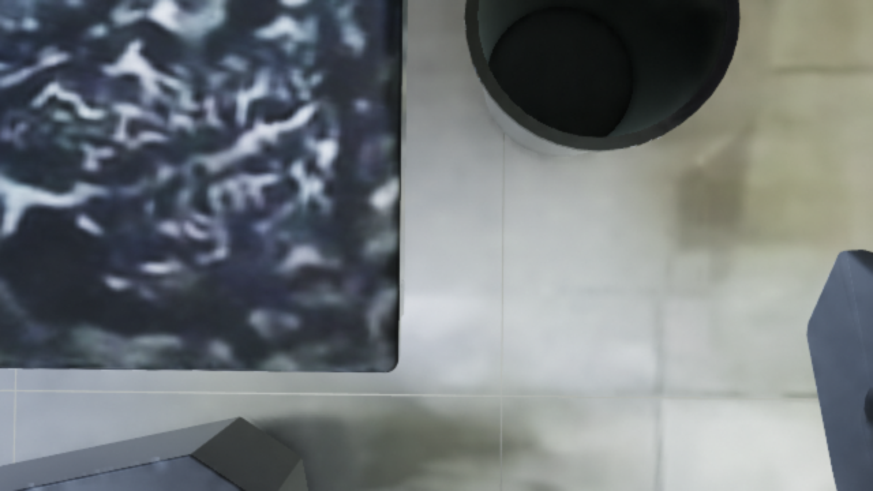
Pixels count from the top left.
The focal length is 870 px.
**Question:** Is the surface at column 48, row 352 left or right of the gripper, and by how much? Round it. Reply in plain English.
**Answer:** 11 cm left, roughly.

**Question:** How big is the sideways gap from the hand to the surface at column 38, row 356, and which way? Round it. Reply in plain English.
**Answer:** About 11 cm left.

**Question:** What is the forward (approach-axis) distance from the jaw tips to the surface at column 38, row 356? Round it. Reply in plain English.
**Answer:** Around 9 cm forward.

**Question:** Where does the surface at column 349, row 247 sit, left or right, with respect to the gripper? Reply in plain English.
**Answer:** I'm going with left.

